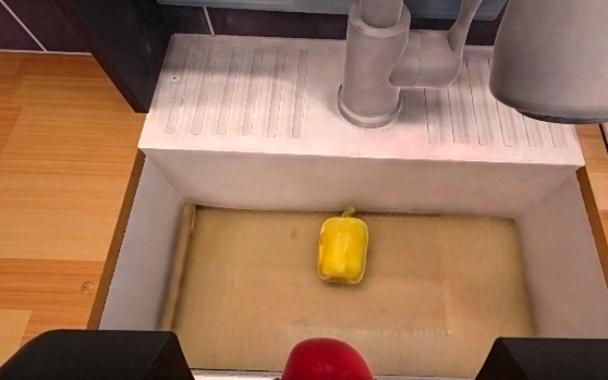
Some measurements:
Question: Estimate how far from the lens point x=487, y=111 is. (Unit: inches) Tell me briefly.
Answer: 10.4 inches or so.

Question: What's the depth to the yellow bell pepper located at x=343, y=231 in inches? Tell me briefly.
Answer: 11.1 inches.

Question: What depth does the camera see the tap lever located at x=447, y=62 at in inches? Tell me briefly.
Answer: Somewhere near 8.6 inches.

Question: Which is farther from the spot the photo was taken from, point x=197, y=114 or point x=81, y=10? Tell me briefly.
Answer: Point x=197, y=114 sits farther back.

Question: What's the depth to point x=99, y=204 in inches? Tell me briefly.
Answer: 9.7 inches, roughly.

Question: Could you check if point x=493, y=171 is closer to the camera than 4.1 inches? Write 1 for yes and 0 for no.
Answer: 0

